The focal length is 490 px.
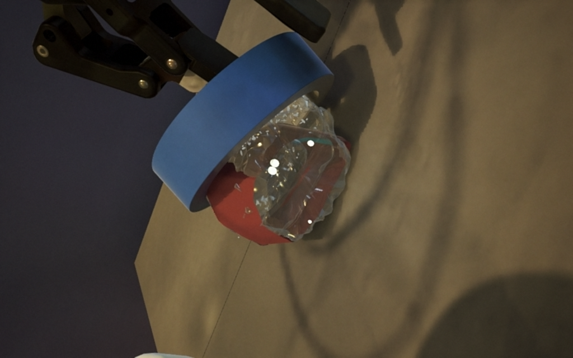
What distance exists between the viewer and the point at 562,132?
0.470 ft

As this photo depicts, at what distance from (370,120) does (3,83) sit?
0.338 m

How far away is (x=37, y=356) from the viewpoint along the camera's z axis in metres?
0.494

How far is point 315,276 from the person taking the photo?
0.229 meters

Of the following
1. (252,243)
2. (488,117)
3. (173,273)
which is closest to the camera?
(488,117)

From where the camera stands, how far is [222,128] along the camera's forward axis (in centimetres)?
18.9

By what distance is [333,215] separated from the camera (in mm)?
230

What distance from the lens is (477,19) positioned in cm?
18.4

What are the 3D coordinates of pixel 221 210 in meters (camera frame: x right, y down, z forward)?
(-0.030, 0.015, 0.226)

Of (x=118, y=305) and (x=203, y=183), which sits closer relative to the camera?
(x=203, y=183)

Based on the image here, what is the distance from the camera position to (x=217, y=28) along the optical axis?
470 millimetres

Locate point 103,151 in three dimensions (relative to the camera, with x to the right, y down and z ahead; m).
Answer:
(-0.173, -0.026, 0.460)

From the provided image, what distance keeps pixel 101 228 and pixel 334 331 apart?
1.122 feet

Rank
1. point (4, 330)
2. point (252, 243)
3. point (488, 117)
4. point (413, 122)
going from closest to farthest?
1. point (488, 117)
2. point (413, 122)
3. point (252, 243)
4. point (4, 330)

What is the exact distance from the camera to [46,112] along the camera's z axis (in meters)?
0.431

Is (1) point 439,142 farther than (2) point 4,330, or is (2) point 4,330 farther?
(2) point 4,330

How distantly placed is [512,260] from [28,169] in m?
0.420

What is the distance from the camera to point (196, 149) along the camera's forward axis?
7.64 inches

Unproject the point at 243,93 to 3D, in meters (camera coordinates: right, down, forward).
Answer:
(-0.017, -0.033, 0.189)

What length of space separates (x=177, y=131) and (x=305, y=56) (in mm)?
63

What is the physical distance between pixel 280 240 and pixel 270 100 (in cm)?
6.7

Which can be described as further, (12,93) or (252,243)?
(12,93)

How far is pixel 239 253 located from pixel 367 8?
0.161 metres
